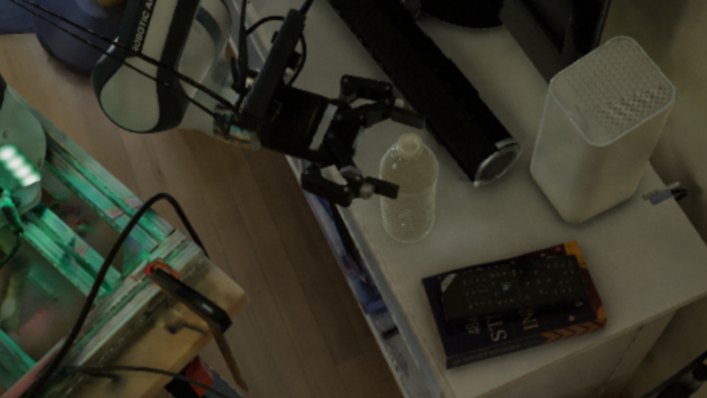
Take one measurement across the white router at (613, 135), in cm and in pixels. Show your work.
Physical size ≈ 13.3 cm
Edge pixels: (545, 105), (651, 152)
Size in the image = √((651 - 545)² + (152 - 105)²) = 116 px
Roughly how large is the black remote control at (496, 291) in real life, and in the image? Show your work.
Physical size ≈ 16.1 cm
Edge pixels: (442, 300), (582, 277)
Size in the image = √((582 - 442)² + (300 - 277)²) = 142 px
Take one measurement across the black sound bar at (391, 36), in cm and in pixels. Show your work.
Physical size ≈ 7.3 cm
Edge pixels: (369, 54), (414, 18)
Size in the image = √((414 - 369)² + (54 - 18)²) = 58 px
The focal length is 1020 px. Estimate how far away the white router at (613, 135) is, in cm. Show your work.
Distance = focal length × physical size / size in the image = 1020 × 13.3 / 116 = 116.9 cm
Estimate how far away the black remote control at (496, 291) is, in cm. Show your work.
Distance = focal length × physical size / size in the image = 1020 × 16.1 / 142 = 115.6 cm
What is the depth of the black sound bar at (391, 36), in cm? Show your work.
Distance = focal length × physical size / size in the image = 1020 × 7.3 / 58 = 128.4 cm
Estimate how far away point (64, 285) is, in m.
1.101
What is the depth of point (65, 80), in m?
2.146
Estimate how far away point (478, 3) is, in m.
1.387
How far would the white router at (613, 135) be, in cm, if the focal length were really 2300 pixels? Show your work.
Distance = focal length × physical size / size in the image = 2300 × 13.3 / 116 = 263.7 cm
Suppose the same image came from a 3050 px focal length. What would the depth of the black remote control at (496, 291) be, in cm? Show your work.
Distance = focal length × physical size / size in the image = 3050 × 16.1 / 142 = 345.8 cm
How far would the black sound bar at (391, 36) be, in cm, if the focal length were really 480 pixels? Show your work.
Distance = focal length × physical size / size in the image = 480 × 7.3 / 58 = 60.4 cm
